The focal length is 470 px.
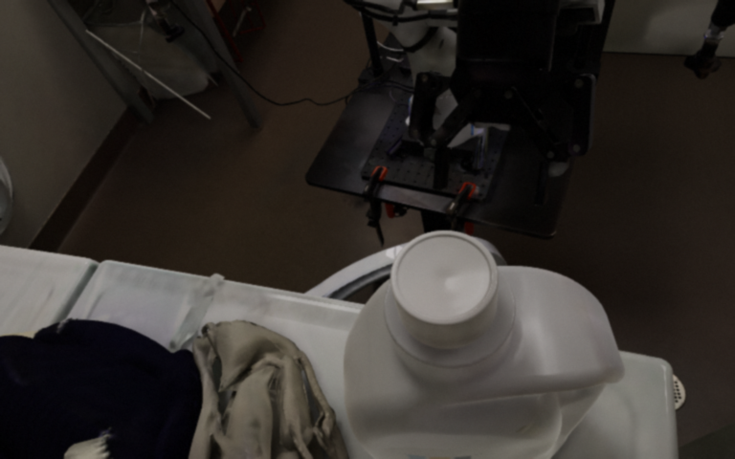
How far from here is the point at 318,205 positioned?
208.1cm

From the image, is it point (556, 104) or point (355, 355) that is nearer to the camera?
point (355, 355)

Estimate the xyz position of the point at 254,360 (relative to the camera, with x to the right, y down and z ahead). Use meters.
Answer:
(-0.114, 0.132, 0.470)

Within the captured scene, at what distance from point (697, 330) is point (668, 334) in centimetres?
8.8

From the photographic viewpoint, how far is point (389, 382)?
249mm

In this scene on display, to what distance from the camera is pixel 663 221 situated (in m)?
1.724

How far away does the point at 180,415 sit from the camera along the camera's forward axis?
408 mm

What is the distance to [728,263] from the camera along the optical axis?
1595 millimetres

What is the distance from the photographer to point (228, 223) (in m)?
2.124

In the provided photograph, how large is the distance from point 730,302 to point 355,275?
135.9 centimetres

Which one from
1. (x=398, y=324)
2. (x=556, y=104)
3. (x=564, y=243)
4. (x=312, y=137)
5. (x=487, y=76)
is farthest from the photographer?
(x=312, y=137)

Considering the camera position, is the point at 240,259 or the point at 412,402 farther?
the point at 240,259

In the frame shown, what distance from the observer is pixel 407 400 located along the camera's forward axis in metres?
0.238

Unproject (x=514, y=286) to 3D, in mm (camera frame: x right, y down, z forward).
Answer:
(80, 31, 253)

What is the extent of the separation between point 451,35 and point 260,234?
1372 millimetres

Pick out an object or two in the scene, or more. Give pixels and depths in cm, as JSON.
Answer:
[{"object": "beige cloth", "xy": [280, 419], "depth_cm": 42.4}]

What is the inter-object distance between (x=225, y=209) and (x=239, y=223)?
12.2 cm

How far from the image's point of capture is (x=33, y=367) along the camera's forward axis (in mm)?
402
